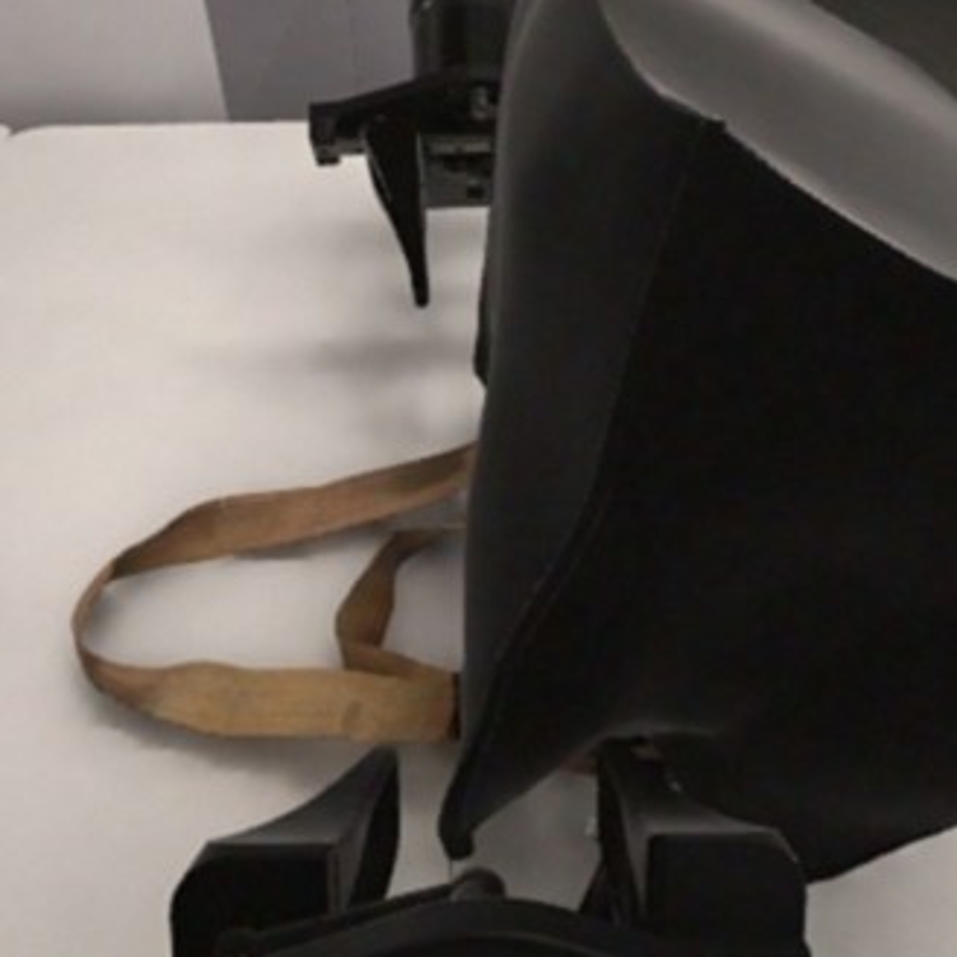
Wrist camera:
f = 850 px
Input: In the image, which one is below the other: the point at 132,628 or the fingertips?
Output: the fingertips
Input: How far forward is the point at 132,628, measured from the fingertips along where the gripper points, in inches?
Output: 5.0 in
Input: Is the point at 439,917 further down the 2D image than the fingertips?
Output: yes
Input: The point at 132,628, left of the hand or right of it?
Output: left
